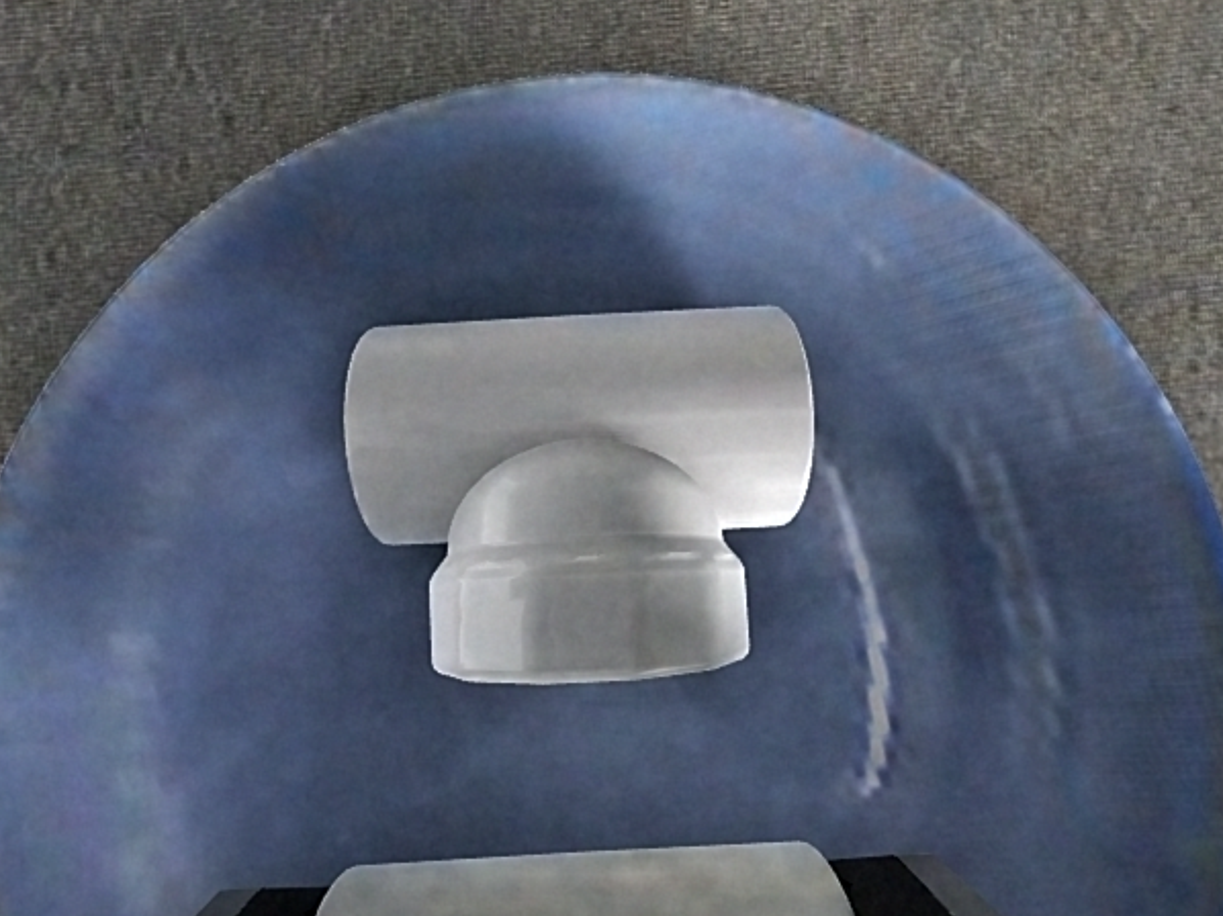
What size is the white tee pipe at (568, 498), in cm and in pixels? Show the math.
Physical size ≈ 6.3 cm
Edge pixels: (360, 509), (807, 487)
Apparent size = √((807 - 360)² + (509 - 487)²) = 448 px
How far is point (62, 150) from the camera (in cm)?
12.9
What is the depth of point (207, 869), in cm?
10.5
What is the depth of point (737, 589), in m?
0.085
